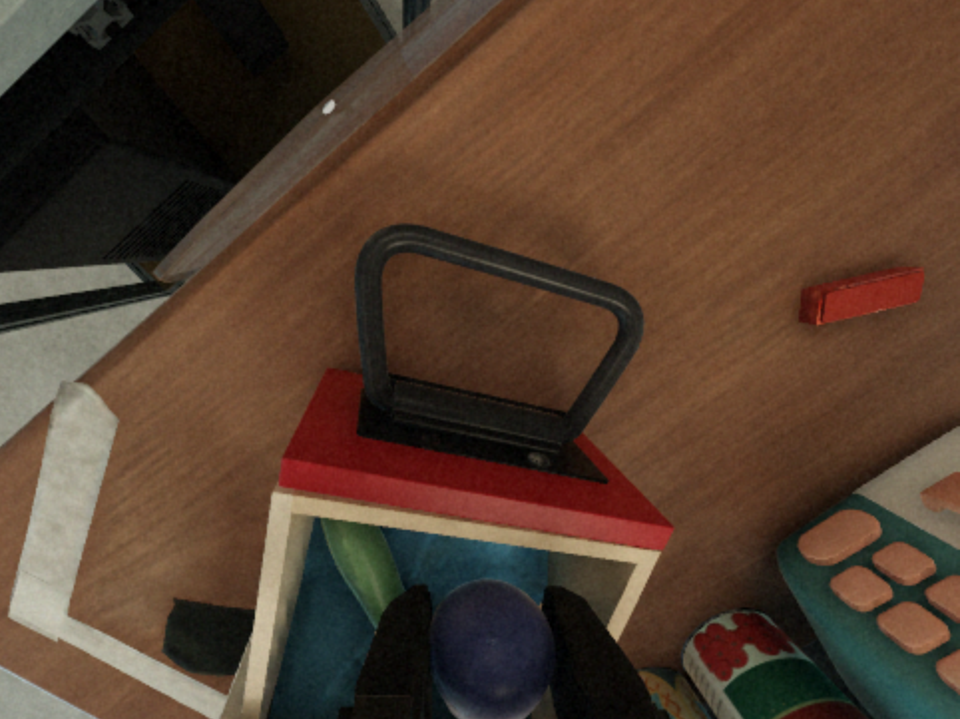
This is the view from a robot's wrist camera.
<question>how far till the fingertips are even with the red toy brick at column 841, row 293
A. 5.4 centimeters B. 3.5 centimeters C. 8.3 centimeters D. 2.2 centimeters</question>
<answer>C</answer>
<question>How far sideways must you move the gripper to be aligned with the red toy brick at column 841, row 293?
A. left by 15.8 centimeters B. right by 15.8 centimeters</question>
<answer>B</answer>
